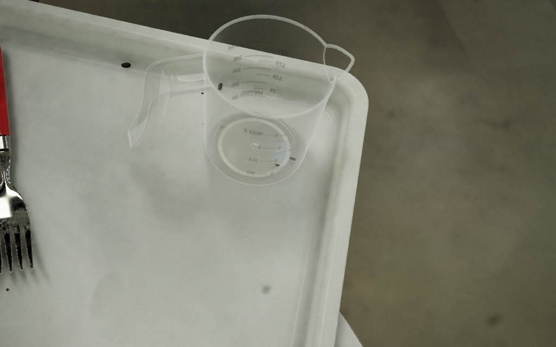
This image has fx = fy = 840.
the surface at column 538, row 154 to the surface at column 495, row 341 depth separation (m) = 0.24
farther from camera (the surface at column 536, row 101 vs the clear measuring cup at column 264, row 144) = surface at column 536, row 101
estimated depth of the surface at column 260, row 13 (m) = 1.68
camera depth of the surface at column 114, row 328 (m) = 0.49
